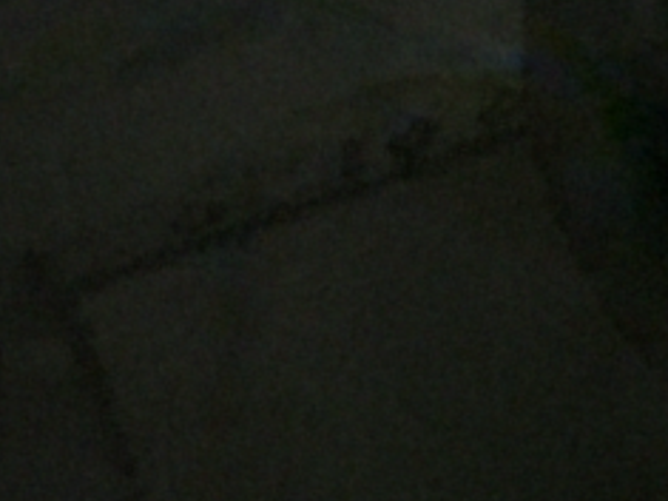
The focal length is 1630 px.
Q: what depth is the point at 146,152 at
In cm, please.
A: about 22.8 cm
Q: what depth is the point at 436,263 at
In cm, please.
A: about 22.0 cm
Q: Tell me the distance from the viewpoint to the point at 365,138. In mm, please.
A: about 229 mm
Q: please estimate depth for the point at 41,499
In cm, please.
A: about 20.4 cm
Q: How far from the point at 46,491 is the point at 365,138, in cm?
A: about 6.6 cm
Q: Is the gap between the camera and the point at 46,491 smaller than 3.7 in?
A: no
